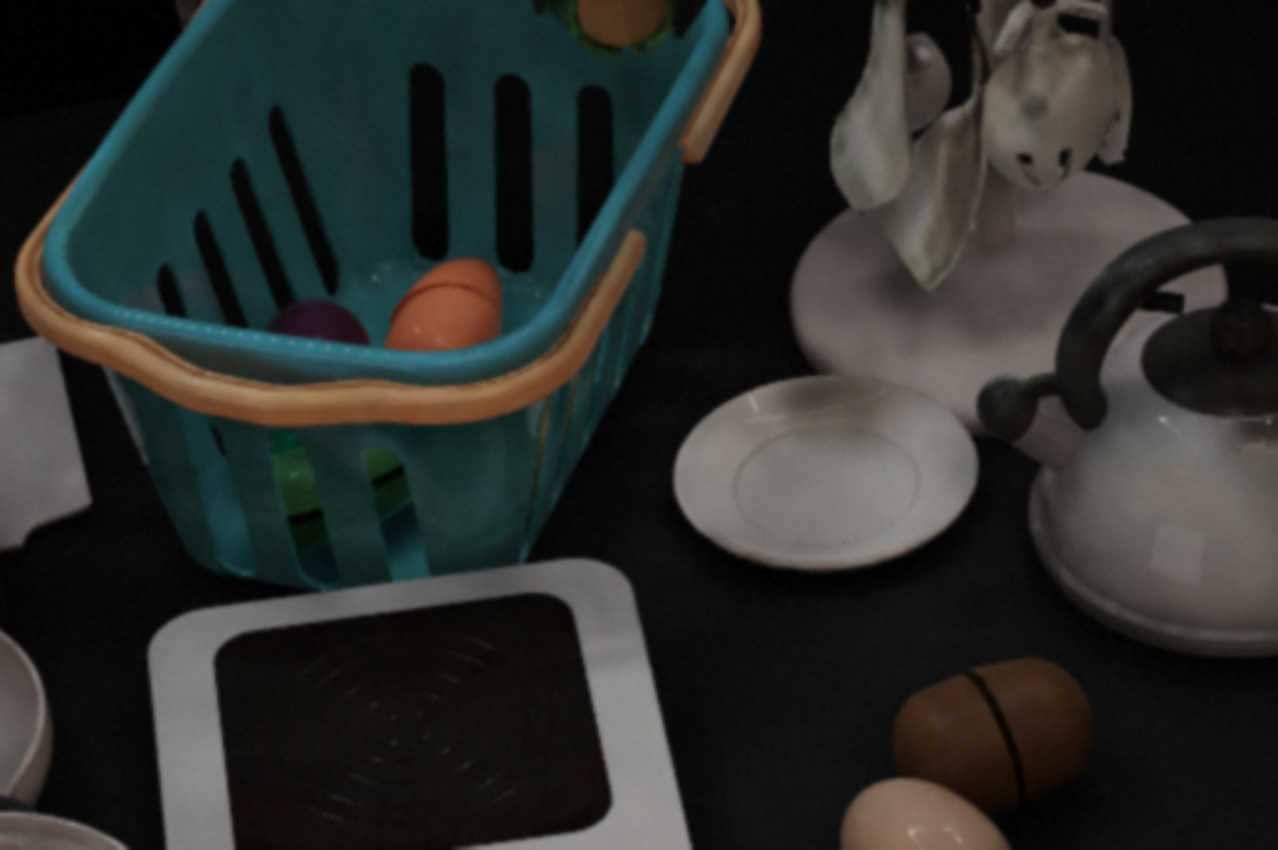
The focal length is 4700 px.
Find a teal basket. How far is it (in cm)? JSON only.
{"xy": [166, 384], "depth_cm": 142.0}
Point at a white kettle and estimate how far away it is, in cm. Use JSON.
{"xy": [1192, 557], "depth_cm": 145.5}
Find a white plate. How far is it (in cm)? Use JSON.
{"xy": [829, 488], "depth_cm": 155.0}
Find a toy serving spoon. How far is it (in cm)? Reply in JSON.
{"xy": [878, 147], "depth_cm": 158.5}
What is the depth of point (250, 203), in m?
1.713
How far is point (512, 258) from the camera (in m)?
1.674
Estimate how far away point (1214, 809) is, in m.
1.420
